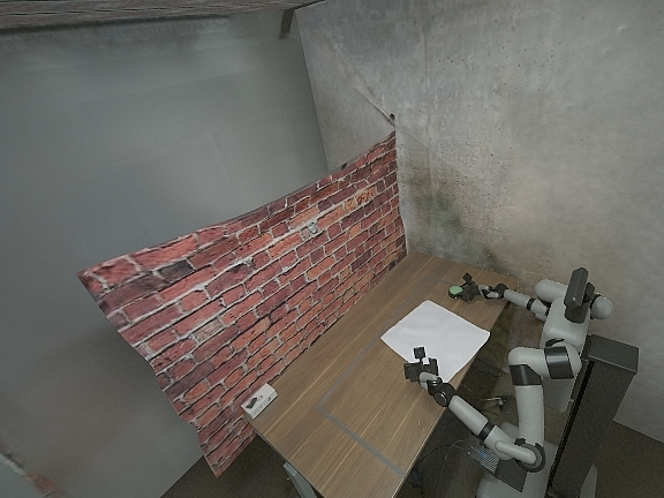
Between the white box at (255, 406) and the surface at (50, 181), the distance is 4.1 ft.
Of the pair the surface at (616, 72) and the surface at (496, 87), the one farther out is the surface at (496, 87).
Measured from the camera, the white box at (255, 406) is 4.8 ft away.
